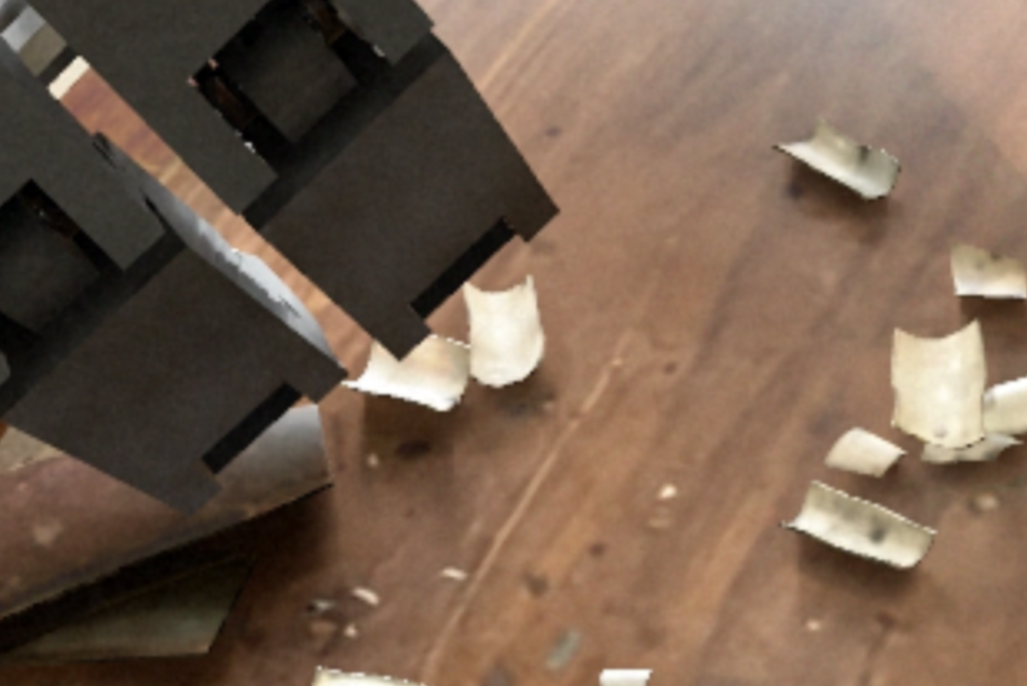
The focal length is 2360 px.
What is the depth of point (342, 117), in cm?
22.4
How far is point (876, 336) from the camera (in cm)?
32.6
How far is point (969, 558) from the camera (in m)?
0.30
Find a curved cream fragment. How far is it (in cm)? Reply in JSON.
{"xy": [876, 531], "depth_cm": 30.3}
